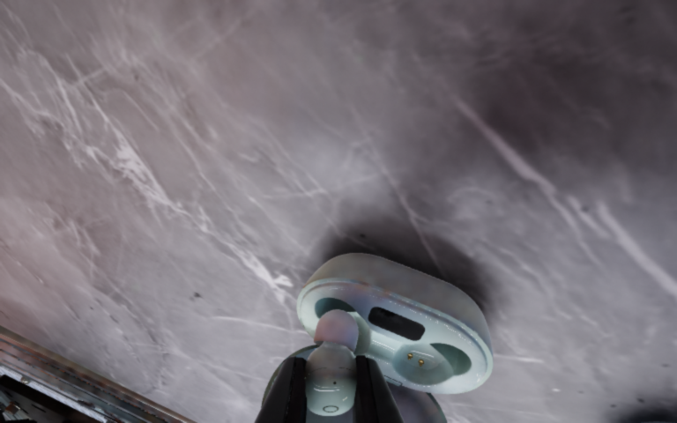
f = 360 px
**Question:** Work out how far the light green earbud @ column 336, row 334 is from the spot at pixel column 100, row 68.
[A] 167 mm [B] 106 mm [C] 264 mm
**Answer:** B

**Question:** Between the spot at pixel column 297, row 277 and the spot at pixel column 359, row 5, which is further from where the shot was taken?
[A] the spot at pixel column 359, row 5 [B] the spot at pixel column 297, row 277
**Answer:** B

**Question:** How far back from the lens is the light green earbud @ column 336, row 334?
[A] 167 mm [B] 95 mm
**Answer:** B

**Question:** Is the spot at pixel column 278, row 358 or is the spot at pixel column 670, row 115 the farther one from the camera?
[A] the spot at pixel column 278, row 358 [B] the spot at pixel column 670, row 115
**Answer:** A

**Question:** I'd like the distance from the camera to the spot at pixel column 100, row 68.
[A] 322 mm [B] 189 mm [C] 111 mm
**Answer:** C

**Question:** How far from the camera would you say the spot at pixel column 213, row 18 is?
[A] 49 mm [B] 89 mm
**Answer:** B

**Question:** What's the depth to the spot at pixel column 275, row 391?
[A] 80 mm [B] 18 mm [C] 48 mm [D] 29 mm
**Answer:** A

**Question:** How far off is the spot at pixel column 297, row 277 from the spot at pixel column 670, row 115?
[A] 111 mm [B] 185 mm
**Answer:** A

